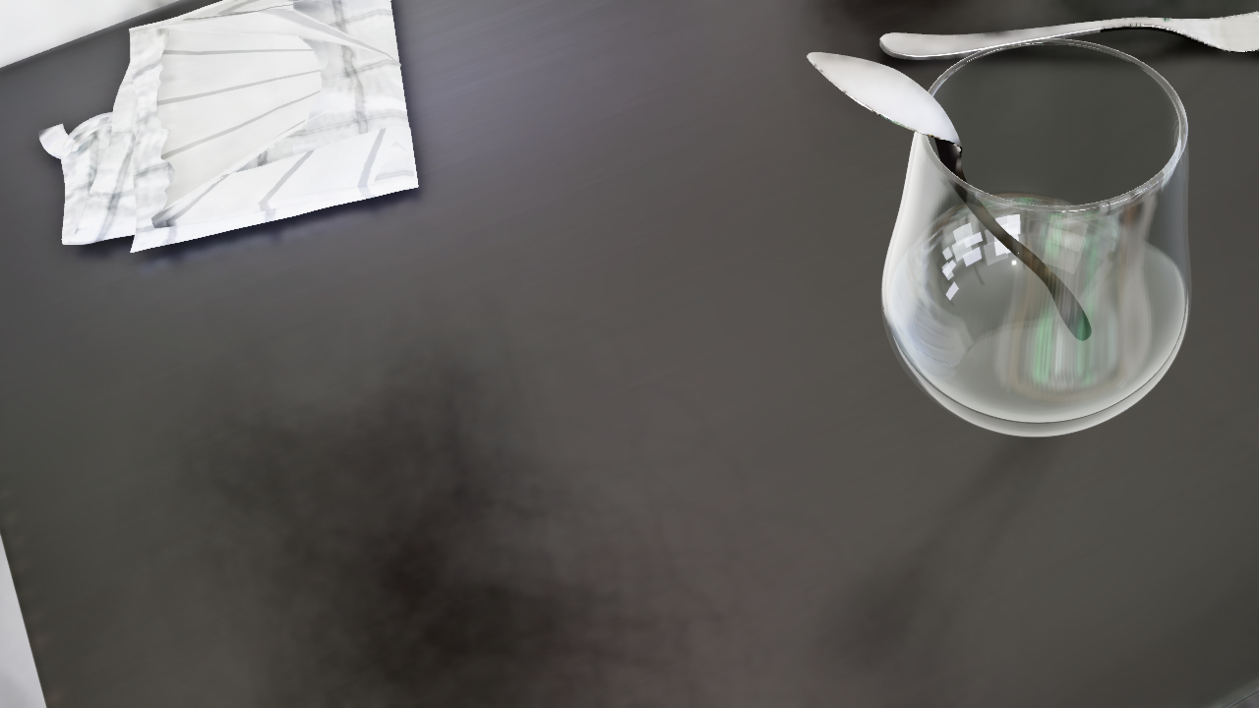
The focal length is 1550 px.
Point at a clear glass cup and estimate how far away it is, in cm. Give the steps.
Position in the image: (1068, 289)
Edges: (1036, 39), (1036, 437)
Span in pixels = 437 - 39 = 398 px
Real span ≈ 11.5 cm
Depth = focal length * real span / span in pixels = 1550 * 11.5 / 398 = 44.8 cm
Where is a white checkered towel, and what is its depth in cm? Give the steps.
Position in the image: (311, 107)
Edges: (51, 154), (401, 77)
Span in pixels = sqrt((401 - 51)^2 + (154 - 77)^2) = 358 px
Real span ≈ 14.6 cm
Depth = focal length * real span / span in pixels = 1550 * 14.6 / 358 = 63.2 cm
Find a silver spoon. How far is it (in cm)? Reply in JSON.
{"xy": [877, 80], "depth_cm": 37.9}
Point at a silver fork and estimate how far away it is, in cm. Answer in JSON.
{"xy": [1229, 29], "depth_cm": 60.0}
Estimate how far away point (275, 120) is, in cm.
62.1
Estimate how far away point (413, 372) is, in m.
0.54
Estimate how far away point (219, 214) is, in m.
0.59
